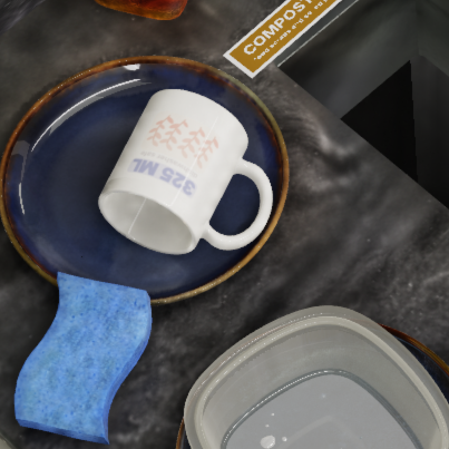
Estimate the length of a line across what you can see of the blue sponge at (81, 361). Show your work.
Physical size ≈ 11.7 cm
Opposite edges: (54, 433), (111, 284)
Size in pixels = √((111 - 54)² + (433 - 284)²) = 160 px
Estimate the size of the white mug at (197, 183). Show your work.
Physical size ≈ 11.9 cm
Opposite edges: (125, 146), (267, 219)
Size in pixels = √((267 - 125)² + (219 - 146)²) = 160 px
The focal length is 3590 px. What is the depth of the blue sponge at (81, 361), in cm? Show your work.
Depth = focal length × physical size / size in pixels = 3590 × 11.7 / 160 = 262.5 cm
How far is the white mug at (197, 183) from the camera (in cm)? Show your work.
Depth = focal length × physical size / size in pixels = 3590 × 11.9 / 160 = 267.0 cm
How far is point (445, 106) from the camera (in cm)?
320.5
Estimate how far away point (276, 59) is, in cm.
278.2
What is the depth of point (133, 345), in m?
2.601
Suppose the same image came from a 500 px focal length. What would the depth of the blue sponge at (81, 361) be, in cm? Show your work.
Depth = focal length × physical size / size in pixels = 500 × 11.7 / 160 = 36.6 cm
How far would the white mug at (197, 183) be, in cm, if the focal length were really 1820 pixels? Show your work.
Depth = focal length × physical size / size in pixels = 1820 × 11.9 / 160 = 135.4 cm
